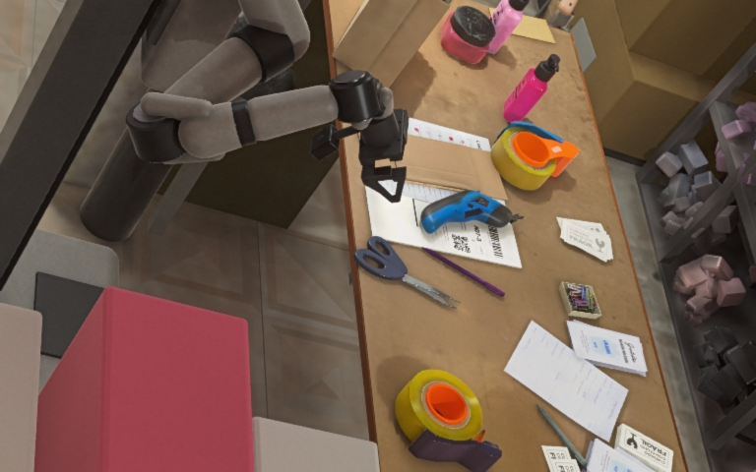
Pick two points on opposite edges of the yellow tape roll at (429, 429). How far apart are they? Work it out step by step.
Physical size ≈ 15.5 cm
Edges: (418, 372), (462, 465)
Apparent size = √((462 − 418)² + (465 − 372)²) = 103 px
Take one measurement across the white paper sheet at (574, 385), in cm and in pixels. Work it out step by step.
Physical size ≈ 20.5 cm
Edges: (517, 345), (617, 416)
Apparent size = √((617 − 517)² + (416 − 345)²) = 123 px
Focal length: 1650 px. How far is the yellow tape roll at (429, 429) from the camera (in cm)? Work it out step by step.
Depth = focal length × physical size ÷ apparent size = 1650 × 15.5 ÷ 103 = 248.3 cm
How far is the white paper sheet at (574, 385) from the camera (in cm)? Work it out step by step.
Depth = focal length × physical size ÷ apparent size = 1650 × 20.5 ÷ 123 = 275.0 cm
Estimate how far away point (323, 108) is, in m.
2.323
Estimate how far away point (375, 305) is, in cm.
265.8
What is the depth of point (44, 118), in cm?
278.9
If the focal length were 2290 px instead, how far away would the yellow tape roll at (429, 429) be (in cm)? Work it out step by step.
Depth = focal length × physical size ÷ apparent size = 2290 × 15.5 ÷ 103 = 344.6 cm
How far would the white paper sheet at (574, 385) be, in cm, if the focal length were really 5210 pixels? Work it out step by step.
Depth = focal length × physical size ÷ apparent size = 5210 × 20.5 ÷ 123 = 868.3 cm
